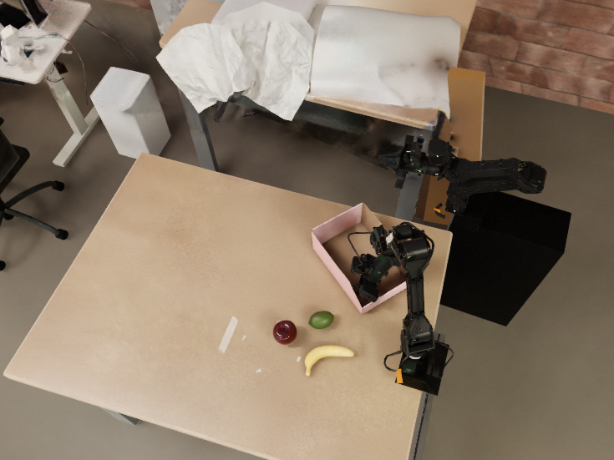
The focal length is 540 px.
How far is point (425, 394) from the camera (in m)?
1.637
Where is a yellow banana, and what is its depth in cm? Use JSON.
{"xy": [342, 350], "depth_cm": 165.8}
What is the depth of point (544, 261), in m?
2.015
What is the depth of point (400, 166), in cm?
174.8
